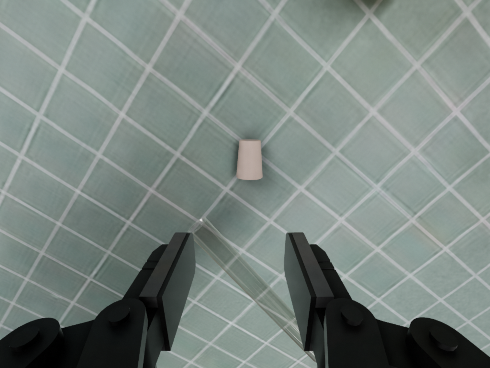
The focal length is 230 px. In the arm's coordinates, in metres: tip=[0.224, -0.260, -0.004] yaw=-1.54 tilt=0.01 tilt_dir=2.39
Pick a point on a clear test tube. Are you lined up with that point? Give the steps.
Clear test tube: pixel (270, 298)
Going straight down, the gripper lands at: (242, 184)
Offset right in the picture ≈ 0.024 m
Offset up in the picture ≈ -0.102 m
Picture right, in the arm's axes = (cos(yaw), sin(yaw)) = (cos(-1.54), sin(-1.54)) = (0.031, -1.000)
Picture up, in the arm's axes = (-sin(yaw), cos(yaw)) = (1.000, 0.031)
Move = offset right × picture right + offset up × picture up = 0.024 × (0.031, -1.000) + (-0.102) × (1.000, 0.031) = (-0.101, -0.027) m
New position = tip + move = (0.224, -0.260) + (-0.101, -0.027) = (0.123, -0.287) m
Length of the move = √((-0.101)² + (-0.027)²) = 0.105 m
Lined up (within 0.02 m)? 0.105 ≥ 0.02, so no
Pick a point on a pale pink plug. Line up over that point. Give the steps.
Pale pink plug: pixel (245, 171)
Going straight down, the gripper lands at: (242, 184)
Offset right in the picture ≈ 0.002 m
Offset up in the picture ≈ 0.016 m
Picture right, in the arm's axes = (cos(yaw), sin(yaw)) = (cos(-1.54), sin(-1.54)) = (0.031, -1.000)
Picture up, in the arm's axes = (-sin(yaw), cos(yaw)) = (1.000, 0.031)
Move = offset right × picture right + offset up × picture up = 0.002 × (0.031, -1.000) + 0.016 × (1.000, 0.031) = (0.016, -0.002) m
New position = tip + move = (0.224, -0.260) + (0.016, -0.002) = (0.240, -0.262) m
Length of the move = √(0.016² + (-0.002)²) = 0.016 m
Lined up to begin with (within 0.02 m)? 0.016 < 0.02, so yes
